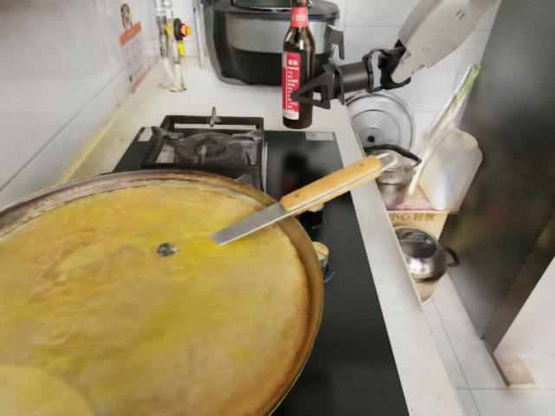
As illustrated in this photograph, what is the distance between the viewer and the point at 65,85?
65.4 cm

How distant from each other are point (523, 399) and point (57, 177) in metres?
1.421

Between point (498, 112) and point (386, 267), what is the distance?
3.291 ft

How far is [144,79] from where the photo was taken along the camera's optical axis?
1.033 metres

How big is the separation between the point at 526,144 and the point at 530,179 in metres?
0.107

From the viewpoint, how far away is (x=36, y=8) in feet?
1.872

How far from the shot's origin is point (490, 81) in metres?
1.328

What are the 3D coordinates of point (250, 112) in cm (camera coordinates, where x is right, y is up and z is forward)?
(-7.1, 24.8, 99.8)

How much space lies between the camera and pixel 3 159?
19.91 inches

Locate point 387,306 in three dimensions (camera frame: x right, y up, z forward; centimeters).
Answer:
(14.4, -12.9, 50.6)

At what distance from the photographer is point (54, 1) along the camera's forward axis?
0.615 m

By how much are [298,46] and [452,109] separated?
0.979m

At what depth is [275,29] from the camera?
1.010 m

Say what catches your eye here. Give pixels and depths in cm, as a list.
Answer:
- dark soy sauce bottle (301, 113): 78.2 cm
- wooden-handled utensil (344, 183): 36.9 cm
- gas stove (232, 169): 64.9 cm
- white bag (454, 160): 144.8 cm
- gas valve (185, 29): 103.9 cm

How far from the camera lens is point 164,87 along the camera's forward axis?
3.675 ft

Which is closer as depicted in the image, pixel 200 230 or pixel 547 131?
pixel 200 230

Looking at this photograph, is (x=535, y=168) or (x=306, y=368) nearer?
(x=306, y=368)

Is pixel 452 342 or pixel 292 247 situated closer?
pixel 292 247
